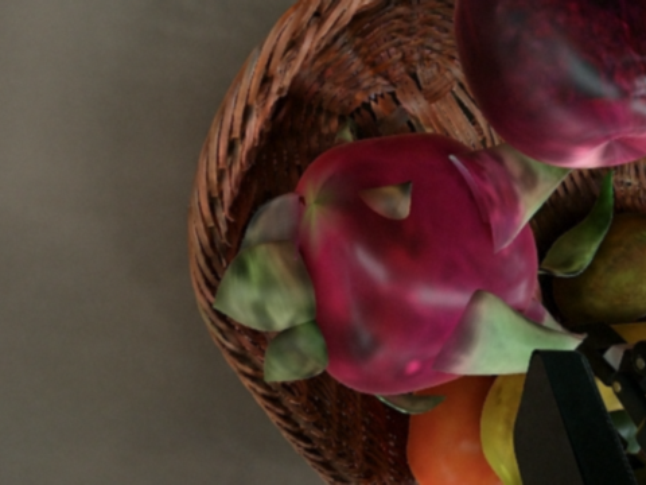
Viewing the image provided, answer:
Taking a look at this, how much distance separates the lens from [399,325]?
275 millimetres

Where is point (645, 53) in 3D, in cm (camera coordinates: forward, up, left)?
(25.6, 5.9, -10.0)

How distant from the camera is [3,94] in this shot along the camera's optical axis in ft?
1.03

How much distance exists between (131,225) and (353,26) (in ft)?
0.42

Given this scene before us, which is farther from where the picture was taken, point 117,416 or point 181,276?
point 117,416

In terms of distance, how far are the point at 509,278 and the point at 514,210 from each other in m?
0.02

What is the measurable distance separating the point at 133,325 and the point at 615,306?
9.13 inches

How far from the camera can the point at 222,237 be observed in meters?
0.30

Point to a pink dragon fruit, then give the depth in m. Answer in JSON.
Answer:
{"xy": [351, 271], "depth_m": 0.272}

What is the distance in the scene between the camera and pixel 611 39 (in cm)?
25.4

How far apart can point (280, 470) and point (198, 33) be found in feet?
0.84

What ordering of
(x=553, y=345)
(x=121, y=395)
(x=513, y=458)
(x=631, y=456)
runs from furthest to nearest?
(x=121, y=395) → (x=631, y=456) → (x=513, y=458) → (x=553, y=345)

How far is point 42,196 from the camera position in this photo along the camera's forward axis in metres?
0.34

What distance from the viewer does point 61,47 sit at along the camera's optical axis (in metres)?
0.31

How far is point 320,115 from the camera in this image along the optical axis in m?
0.35

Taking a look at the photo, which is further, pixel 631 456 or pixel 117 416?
pixel 117 416

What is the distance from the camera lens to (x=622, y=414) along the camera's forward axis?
0.41 m

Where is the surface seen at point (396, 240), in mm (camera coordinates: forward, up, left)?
(271, 1, -24)
